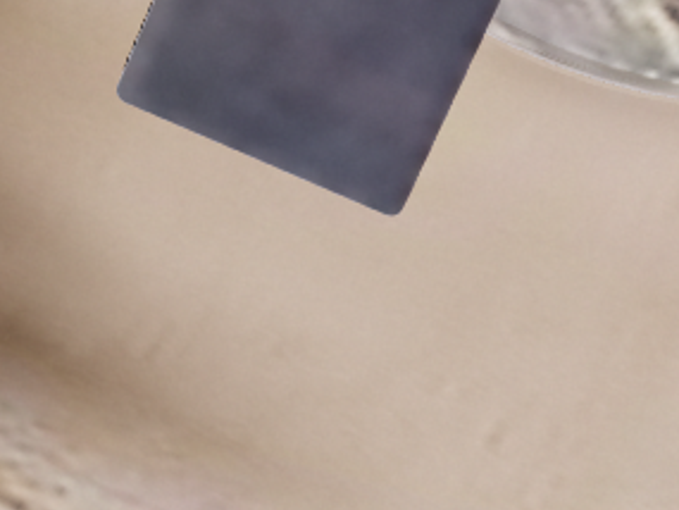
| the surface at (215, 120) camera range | 56 cm |
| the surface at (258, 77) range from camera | 56 cm |
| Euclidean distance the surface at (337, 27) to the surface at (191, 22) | 1 cm |
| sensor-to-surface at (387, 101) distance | 56 cm |
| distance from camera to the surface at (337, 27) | 55 cm |
